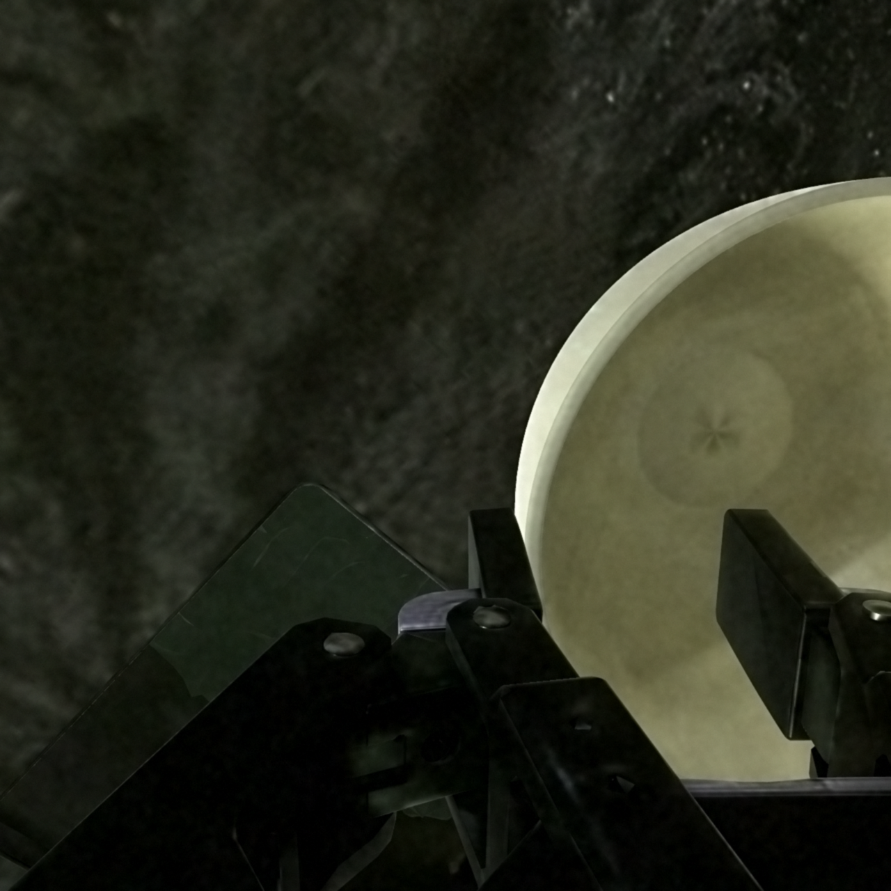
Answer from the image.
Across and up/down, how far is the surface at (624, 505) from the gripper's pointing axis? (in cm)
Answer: Move 2.5 cm right and 3.2 cm down.
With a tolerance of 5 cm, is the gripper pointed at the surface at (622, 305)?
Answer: Yes
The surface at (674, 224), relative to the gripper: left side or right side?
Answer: Right.
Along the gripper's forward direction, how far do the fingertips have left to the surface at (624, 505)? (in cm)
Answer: About 10.7 cm.
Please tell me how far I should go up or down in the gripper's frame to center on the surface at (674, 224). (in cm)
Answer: It's 4.6 cm up in the gripper's frame.
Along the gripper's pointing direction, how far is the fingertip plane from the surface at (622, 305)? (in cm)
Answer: 4.2 cm forward.
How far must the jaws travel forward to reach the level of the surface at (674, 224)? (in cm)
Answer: Something like 11.5 cm.
